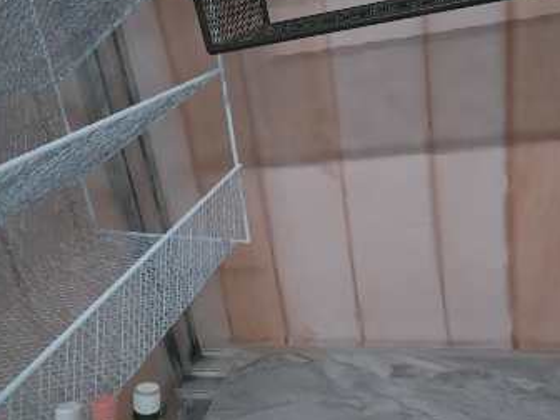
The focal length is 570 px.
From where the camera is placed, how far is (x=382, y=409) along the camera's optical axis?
0.39m

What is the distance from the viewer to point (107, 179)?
0.46 metres

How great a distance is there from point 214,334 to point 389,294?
0.564 feet

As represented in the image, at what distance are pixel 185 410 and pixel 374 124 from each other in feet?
0.90

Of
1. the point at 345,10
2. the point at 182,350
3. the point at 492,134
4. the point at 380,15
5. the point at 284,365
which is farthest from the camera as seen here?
the point at 182,350

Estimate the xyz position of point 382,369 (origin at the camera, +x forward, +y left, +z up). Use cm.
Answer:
(43.0, -7.8, -12.1)

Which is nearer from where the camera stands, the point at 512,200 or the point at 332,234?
the point at 512,200

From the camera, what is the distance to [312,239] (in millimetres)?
482

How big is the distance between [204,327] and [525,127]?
321 mm

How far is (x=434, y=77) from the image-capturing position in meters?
0.42

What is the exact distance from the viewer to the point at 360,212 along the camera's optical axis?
1.522ft

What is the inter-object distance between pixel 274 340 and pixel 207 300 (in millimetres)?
73

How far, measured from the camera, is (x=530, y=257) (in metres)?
0.44

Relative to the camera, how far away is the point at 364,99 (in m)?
0.43

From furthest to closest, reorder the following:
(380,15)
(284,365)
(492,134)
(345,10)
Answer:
(284,365), (492,134), (345,10), (380,15)

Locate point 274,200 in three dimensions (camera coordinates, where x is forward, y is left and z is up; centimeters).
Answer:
(47.8, 0.5, 0.7)

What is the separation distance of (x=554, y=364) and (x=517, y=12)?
0.24 meters

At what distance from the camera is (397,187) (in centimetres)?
45.0

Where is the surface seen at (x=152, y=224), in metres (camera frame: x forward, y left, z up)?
(0.474, 0.108, -0.012)

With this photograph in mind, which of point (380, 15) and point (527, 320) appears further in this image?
point (527, 320)

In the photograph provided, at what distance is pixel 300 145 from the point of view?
1.497ft

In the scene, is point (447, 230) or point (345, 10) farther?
point (447, 230)

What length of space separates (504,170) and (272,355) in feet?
0.75
